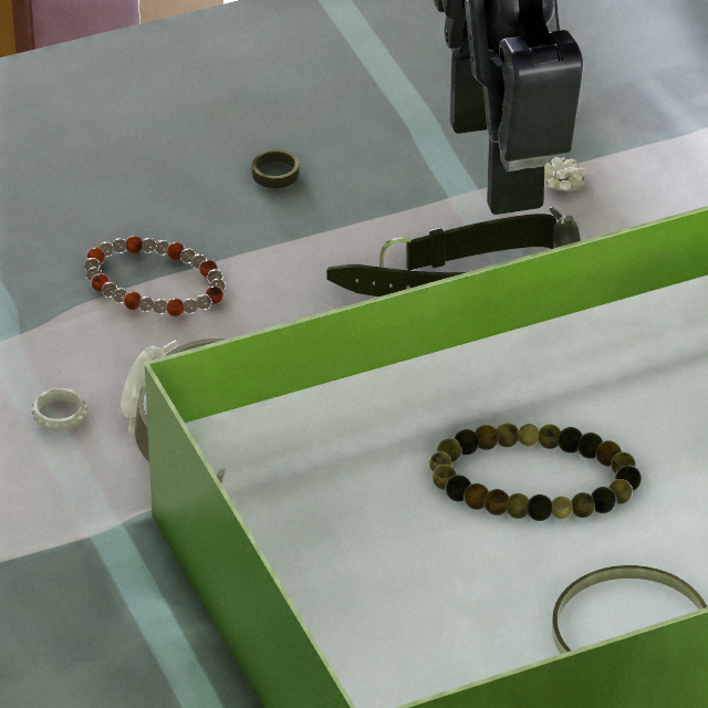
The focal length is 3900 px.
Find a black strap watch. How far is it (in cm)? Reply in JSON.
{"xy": [492, 233], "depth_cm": 161.9}
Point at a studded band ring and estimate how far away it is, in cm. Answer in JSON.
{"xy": [40, 420], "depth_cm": 154.3}
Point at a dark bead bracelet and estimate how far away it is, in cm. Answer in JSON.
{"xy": [543, 507], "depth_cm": 150.4}
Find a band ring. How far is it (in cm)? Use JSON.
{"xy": [282, 183], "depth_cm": 166.4}
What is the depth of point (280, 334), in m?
1.481
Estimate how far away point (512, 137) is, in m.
1.510
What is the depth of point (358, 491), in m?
1.517
